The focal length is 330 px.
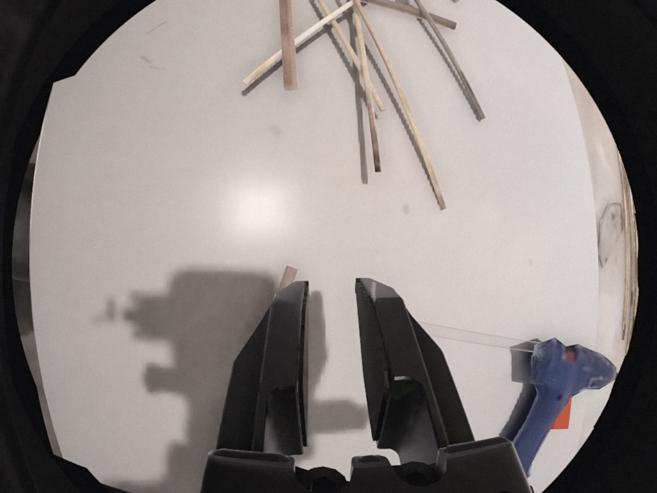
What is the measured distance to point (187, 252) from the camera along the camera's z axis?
14.9 cm

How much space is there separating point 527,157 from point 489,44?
92 mm

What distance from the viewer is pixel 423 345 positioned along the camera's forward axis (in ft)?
0.238

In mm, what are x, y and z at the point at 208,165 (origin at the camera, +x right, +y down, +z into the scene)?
(-59, -40, 152)

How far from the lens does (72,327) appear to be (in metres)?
0.133

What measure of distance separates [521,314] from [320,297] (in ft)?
0.451

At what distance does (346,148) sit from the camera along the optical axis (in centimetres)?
16.8

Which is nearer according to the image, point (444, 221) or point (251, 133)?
point (251, 133)

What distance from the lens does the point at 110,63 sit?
5.50 inches

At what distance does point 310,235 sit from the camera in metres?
0.162

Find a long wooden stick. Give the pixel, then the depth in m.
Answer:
(373, 34), 0.160 m

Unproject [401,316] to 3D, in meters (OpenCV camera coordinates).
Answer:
(0.016, 0.016, 0.072)

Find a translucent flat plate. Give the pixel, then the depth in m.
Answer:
[609, 234], 0.221 m

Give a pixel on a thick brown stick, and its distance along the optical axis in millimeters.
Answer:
(289,38), 143 millimeters

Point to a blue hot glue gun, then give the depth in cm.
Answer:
(576, 366), 17.7 cm

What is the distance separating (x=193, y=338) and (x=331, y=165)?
0.111 metres

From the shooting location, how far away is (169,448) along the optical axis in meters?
0.141

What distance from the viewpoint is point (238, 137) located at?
15.6 cm

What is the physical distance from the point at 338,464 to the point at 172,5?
0.291 meters

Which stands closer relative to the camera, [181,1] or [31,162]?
[181,1]
